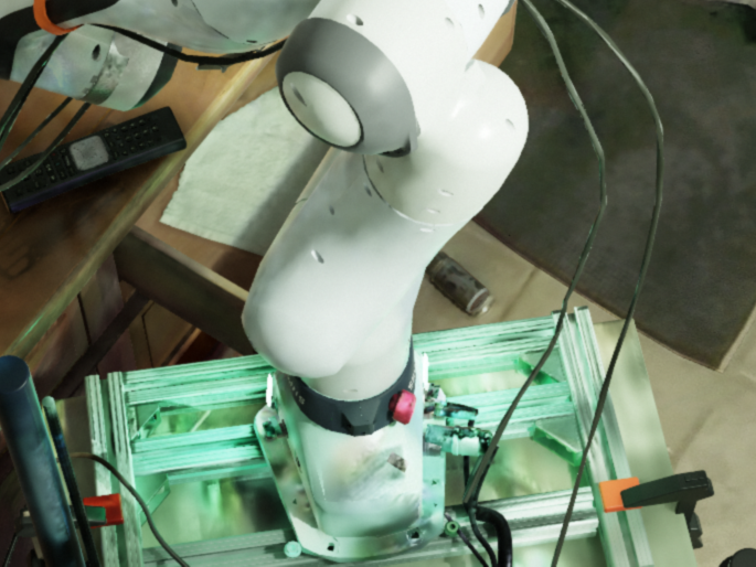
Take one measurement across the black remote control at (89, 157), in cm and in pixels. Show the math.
Real size: about 4.8 cm
Edges: (82, 136), (98, 179)
Size in the image = sqrt((98 - 82)^2 + (179 - 136)^2) = 46 px
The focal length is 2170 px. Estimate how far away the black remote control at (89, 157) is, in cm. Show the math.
Distance from the camera = focal length * real size / size in the image = 2170 * 4.8 / 46 = 226.4 cm
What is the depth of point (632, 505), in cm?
204.3
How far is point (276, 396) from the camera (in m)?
2.117
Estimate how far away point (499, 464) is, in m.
2.128
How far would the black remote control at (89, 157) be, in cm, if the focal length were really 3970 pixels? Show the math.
Distance from the camera = focal length * real size / size in the image = 3970 * 4.8 / 46 = 414.3 cm
